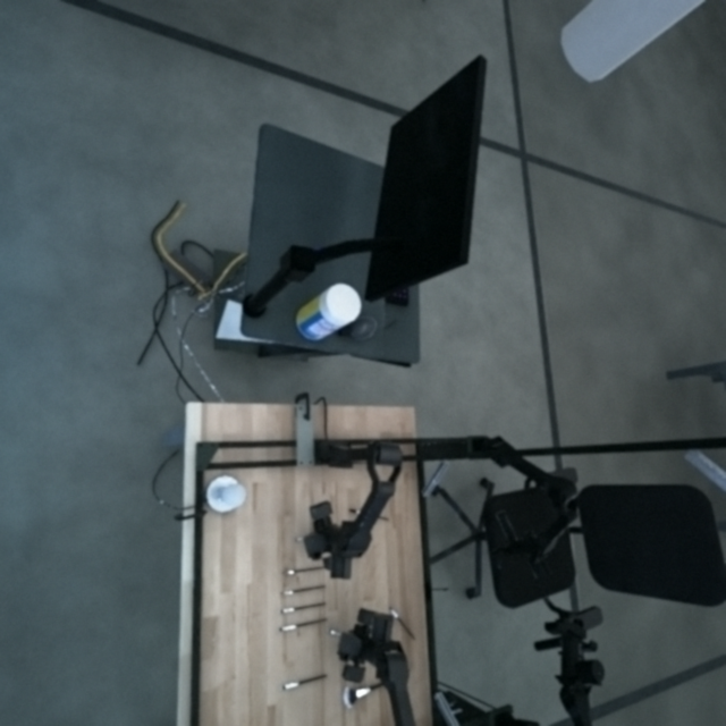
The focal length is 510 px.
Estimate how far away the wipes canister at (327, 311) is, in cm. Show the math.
Real size ≈ 10.0 cm
Endpoints: (319, 296), (337, 328)
Size in pixels = √((337 − 319)² + (328 − 296)²) = 37 px
Depth = focal length × real size ÷ size in pixels = 510 × 10.0 ÷ 37 = 137.8 cm
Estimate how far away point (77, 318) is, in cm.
202.6
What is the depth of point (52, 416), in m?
1.921
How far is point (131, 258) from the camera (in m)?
2.168
